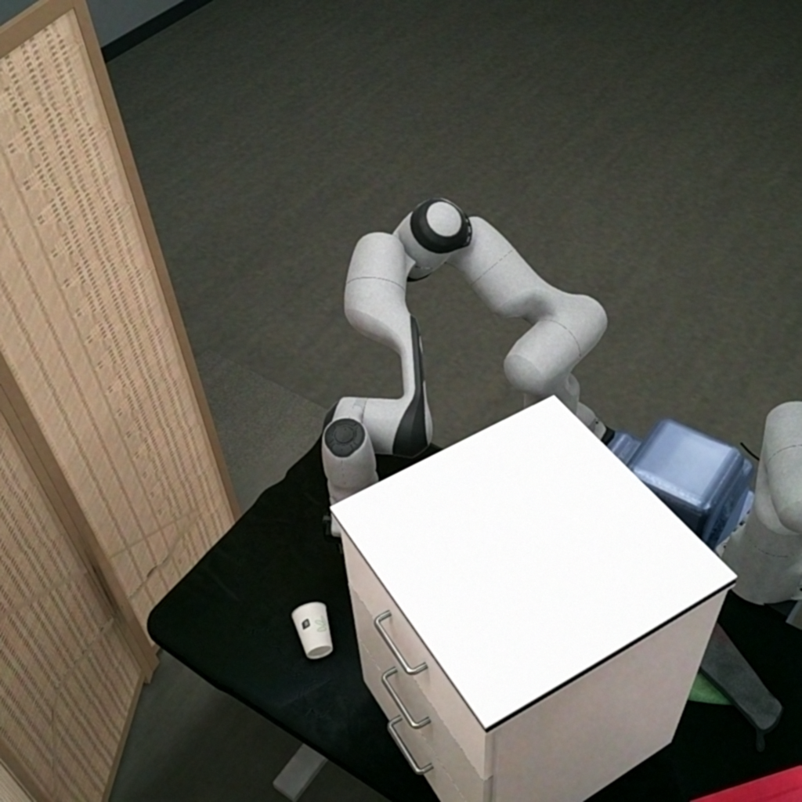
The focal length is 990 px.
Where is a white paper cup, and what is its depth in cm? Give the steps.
Pixel: (305, 624)
Endpoints: (307, 604), (316, 658)
Apparent size = √((316 − 307)² + (658 − 604)²) = 55 px
True size ≈ 10.4 cm
Depth = focal length × true size ÷ apparent size = 990 × 10.4 ÷ 55 = 187.2 cm
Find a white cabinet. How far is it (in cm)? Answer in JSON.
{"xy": [558, 686], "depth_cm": 122.3}
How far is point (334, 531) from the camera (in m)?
1.69
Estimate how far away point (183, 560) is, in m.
2.69
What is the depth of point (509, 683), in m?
1.22
